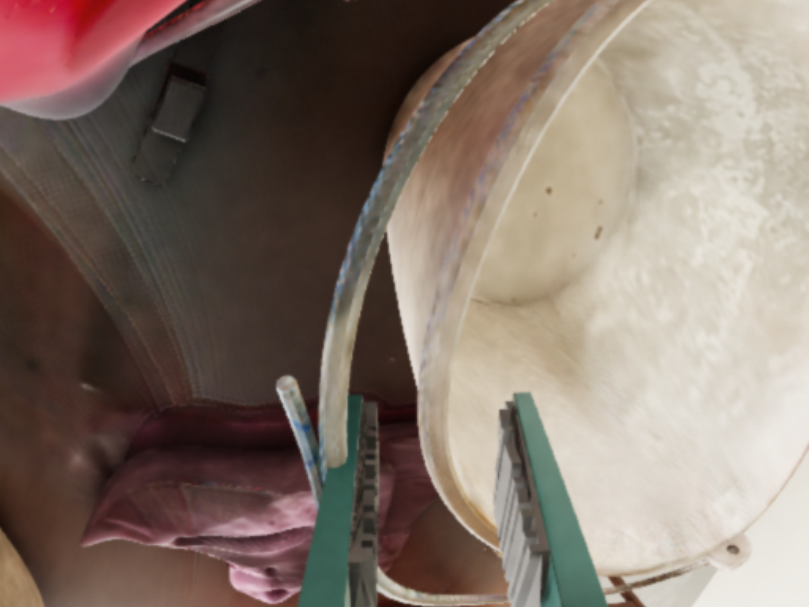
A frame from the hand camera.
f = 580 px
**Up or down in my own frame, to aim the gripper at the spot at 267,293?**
down

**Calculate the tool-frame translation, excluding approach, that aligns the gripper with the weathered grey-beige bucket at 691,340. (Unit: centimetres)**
right 14.6, then down 7.2

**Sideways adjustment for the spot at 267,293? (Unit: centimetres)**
left 7.6

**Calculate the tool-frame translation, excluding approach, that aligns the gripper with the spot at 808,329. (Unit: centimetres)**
right 19.9, then down 5.0

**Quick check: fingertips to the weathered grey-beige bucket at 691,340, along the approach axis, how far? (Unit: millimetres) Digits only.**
135

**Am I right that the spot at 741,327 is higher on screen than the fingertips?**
yes

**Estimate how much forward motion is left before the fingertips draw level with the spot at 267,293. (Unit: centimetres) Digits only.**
15.3

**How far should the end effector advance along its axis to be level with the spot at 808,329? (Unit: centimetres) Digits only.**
10.5

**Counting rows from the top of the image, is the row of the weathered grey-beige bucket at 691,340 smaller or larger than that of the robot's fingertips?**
smaller

